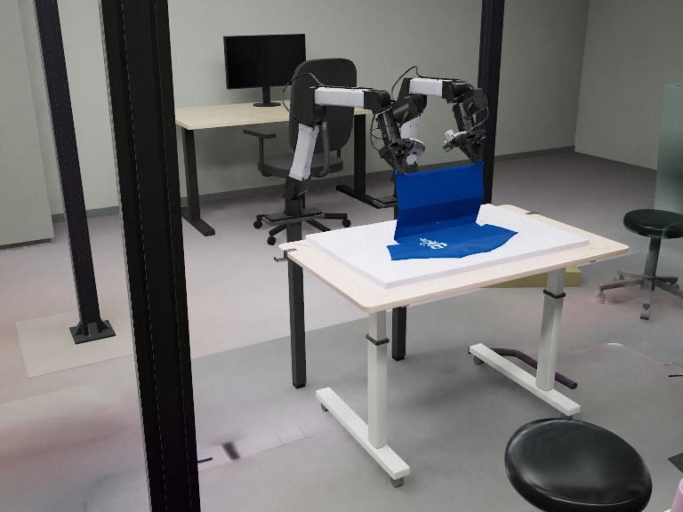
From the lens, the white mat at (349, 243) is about 2.29 m away.
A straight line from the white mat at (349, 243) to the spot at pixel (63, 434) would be 1.21 m long.
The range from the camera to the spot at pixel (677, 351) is 3.00 m.
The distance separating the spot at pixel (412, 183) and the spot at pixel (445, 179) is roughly 0.13 m.
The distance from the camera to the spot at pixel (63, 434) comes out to 2.46 m.
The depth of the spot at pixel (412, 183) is 2.22 m.
